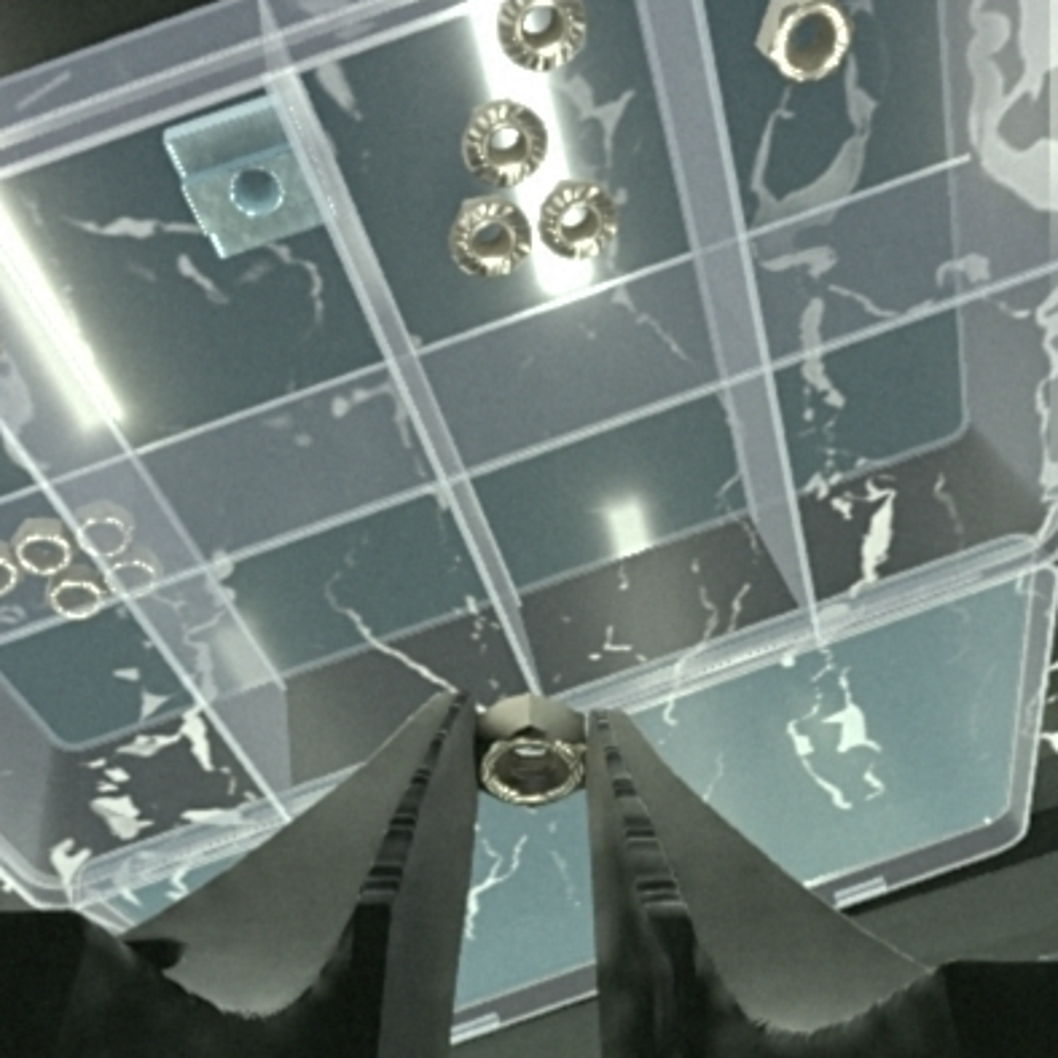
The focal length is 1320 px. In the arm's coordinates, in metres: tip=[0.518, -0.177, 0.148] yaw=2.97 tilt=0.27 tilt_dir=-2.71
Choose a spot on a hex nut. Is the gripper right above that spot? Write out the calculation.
Hex nut: pixel (839, 28)
Spot straight below the gripper: (411, 259)
Offset right in the image ≈ 0.065 m
Offset up in the image ≈ 0.036 m
Image right, in the arm's axes = (cos(yaw), sin(yaw)) = (cos(2.97), sin(2.97)) = (-0.985, 0.171)
Image up, in the arm's axes = (-sin(yaw), cos(yaw)) = (-0.171, -0.985)
Move = offset right × image right + offset up × image up = 0.065 × (-0.985, 0.171) + 0.036 × (-0.171, -0.985) = (-0.070, -0.024) m
Target = tip + move = (0.518, -0.177) + (-0.070, -0.024) = (0.448, -0.201) m
Distance to move = √((-0.070)² + (-0.024)²) = 0.074 m
Lined up (within 0.02 m)? 0.074 ≥ 0.02, so no
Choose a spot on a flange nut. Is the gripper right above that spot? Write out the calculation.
Flange nut: pixel (527, 52)
Spot straight below the gripper: (411, 259)
Offset right in the image ≈ 0.018 m
Offset up in the image ≈ 0.033 m
Image right, in the arm's axes = (cos(yaw), sin(yaw)) = (cos(2.97), sin(2.97)) = (-0.985, 0.171)
Image up, in the arm's axes = (-sin(yaw), cos(yaw)) = (-0.171, -0.985)
Move = offset right × image right + offset up × image up = 0.018 × (-0.985, 0.171) + 0.033 × (-0.171, -0.985) = (-0.023, -0.029) m
Target = tip + move = (0.518, -0.177) + (-0.023, -0.029) = (0.495, -0.206) m
Distance to move = √((-0.023)² + (-0.029)²) = 0.037 m
Lined up (within 0.02 m)? 0.037 ≥ 0.02, so no
